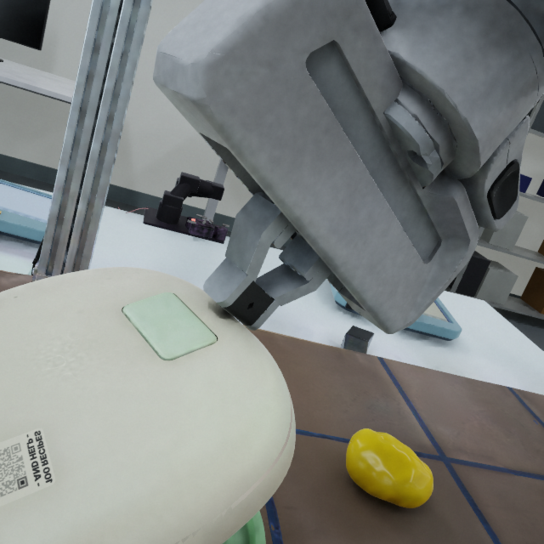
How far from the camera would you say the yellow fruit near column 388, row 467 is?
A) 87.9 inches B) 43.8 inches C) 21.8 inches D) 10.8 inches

C)

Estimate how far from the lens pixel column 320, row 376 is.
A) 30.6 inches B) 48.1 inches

A)

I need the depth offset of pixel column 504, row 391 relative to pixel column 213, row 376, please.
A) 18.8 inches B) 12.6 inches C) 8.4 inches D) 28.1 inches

D)

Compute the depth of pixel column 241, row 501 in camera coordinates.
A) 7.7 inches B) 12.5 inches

A)

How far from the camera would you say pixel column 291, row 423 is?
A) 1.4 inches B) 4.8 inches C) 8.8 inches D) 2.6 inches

C)

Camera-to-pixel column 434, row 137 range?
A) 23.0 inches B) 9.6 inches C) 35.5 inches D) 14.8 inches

B)

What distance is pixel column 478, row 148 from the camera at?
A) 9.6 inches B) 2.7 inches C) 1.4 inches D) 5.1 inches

A)

